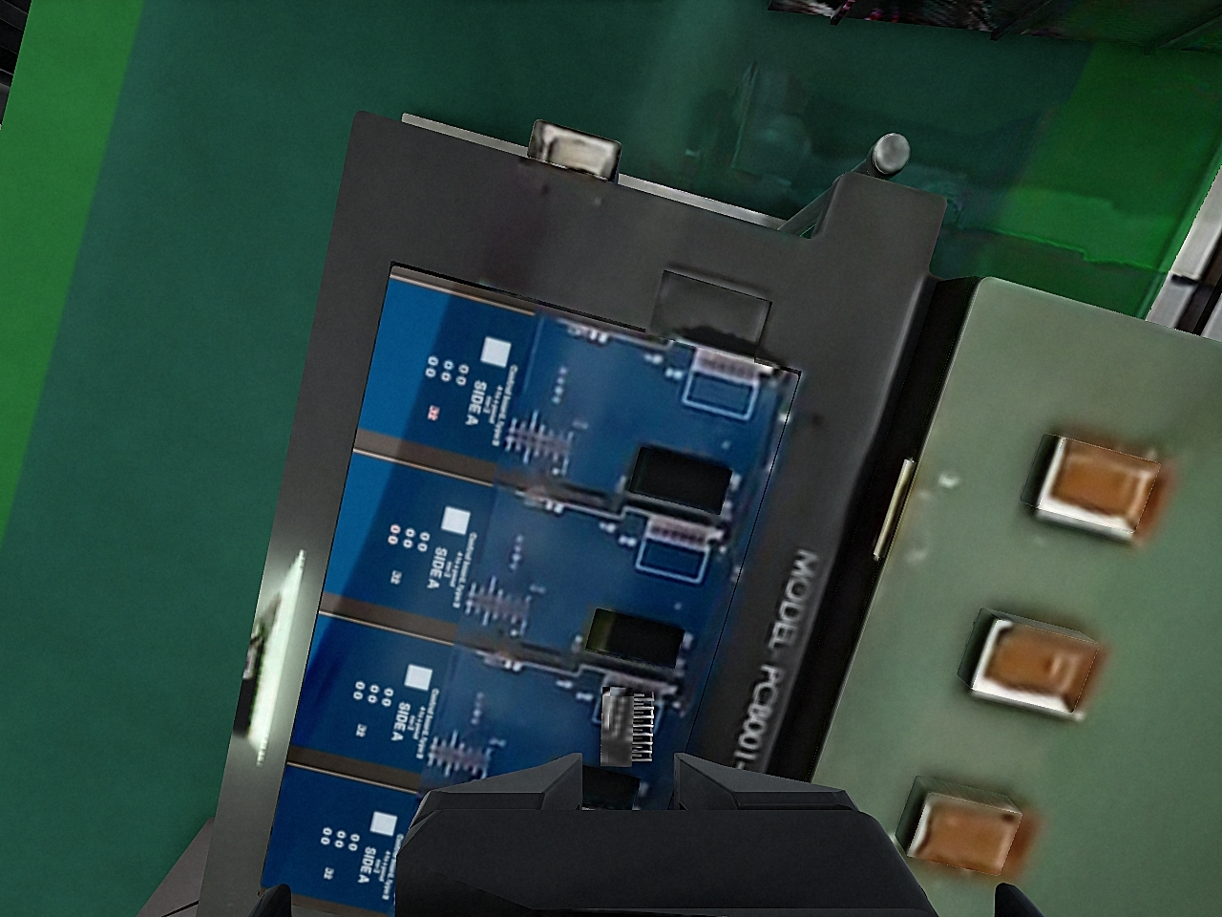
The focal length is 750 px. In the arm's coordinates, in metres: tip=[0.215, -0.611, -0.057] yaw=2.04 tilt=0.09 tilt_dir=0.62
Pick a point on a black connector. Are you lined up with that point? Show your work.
Black connector: pixel (619, 730)
Going straight down, the gripper lands at: (626, 743)
Gap right in the image ≈ -0.003 m
Gap up in the image ≈ 0.004 m
Image right, in the arm's axes = (cos(yaw), sin(yaw)) = (cos(2.04), sin(2.04)) = (-0.452, 0.892)
Image up, in the arm's axes = (-sin(yaw), cos(yaw)) = (-0.892, -0.452)
Move = gap right × image right + gap up × image up = -0.003 × (-0.452, 0.892) + 0.004 × (-0.892, -0.452) = (-0.002, -0.004) m
Goal = tip + move = (0.215, -0.611) + (-0.002, -0.004) = (0.213, -0.615) m
Length of the move = √((-0.002)² + (-0.004)²) = 0.004 m
Lined up (within 0.02 m)? 0.004 < 0.02, so yes
